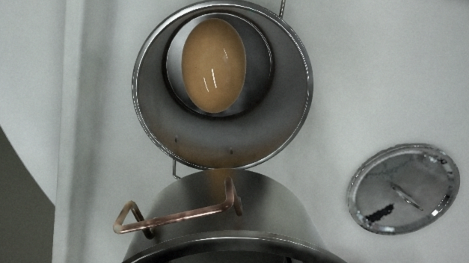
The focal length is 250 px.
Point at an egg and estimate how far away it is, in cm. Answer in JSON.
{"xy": [215, 92], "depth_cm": 15.6}
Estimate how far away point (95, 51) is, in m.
0.180
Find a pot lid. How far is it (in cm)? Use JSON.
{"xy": [397, 201], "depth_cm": 23.6}
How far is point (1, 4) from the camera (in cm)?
18.6
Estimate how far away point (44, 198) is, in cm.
113.9
